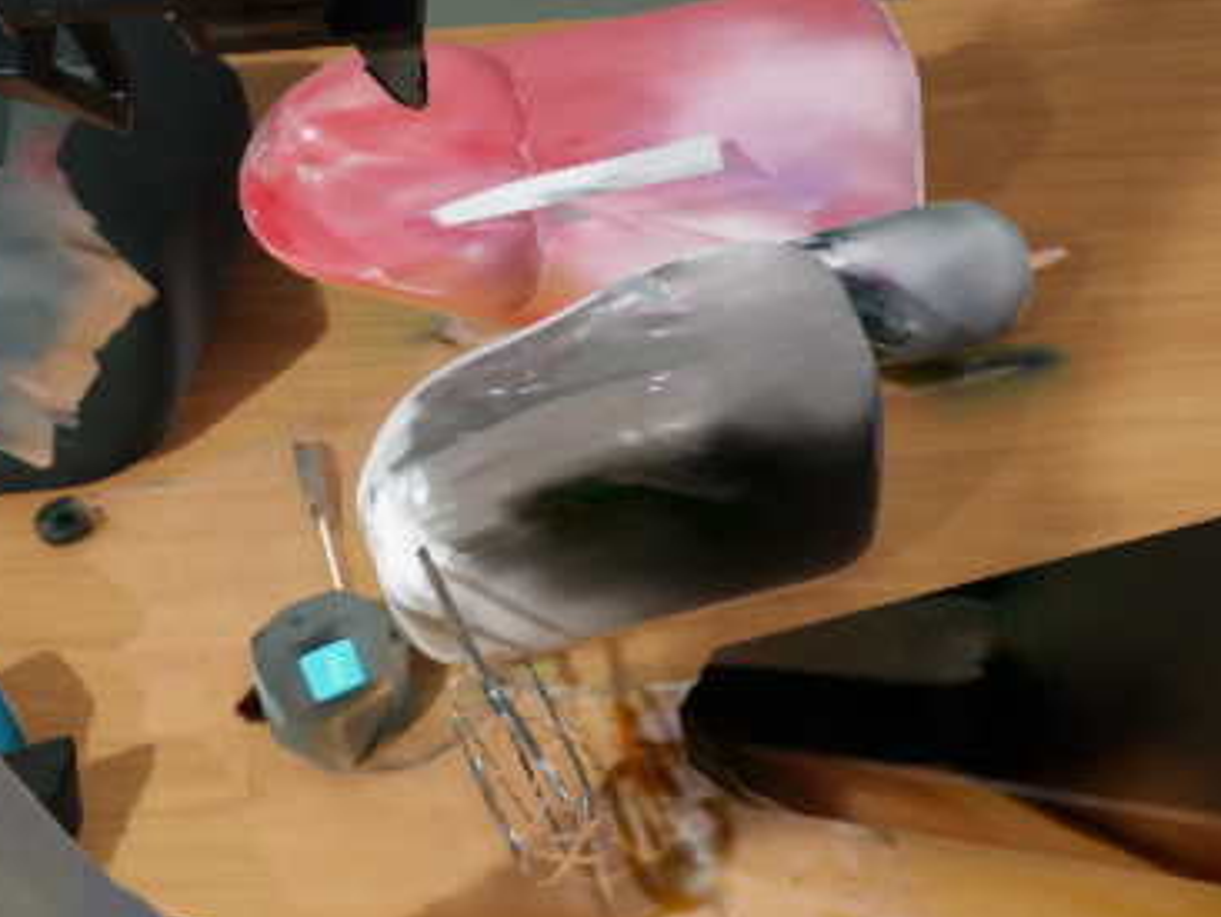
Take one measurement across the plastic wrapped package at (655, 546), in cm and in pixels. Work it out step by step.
Real size ≈ 21.4 cm
Opposite edges: (432, 656), (886, 433)
Size in the image = sqrt((886 - 432)^2 + (656 - 433)^2) = 506 px
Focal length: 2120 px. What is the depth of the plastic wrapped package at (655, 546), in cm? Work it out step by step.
Distance = focal length * real size / size in the image = 2120 * 21.4 / 506 = 89.7 cm
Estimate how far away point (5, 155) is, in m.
1.012
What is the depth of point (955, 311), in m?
1.032
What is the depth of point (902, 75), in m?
1.041
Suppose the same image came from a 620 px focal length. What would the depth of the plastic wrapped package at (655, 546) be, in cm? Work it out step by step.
Distance = focal length * real size / size in the image = 620 * 21.4 / 506 = 26.2 cm
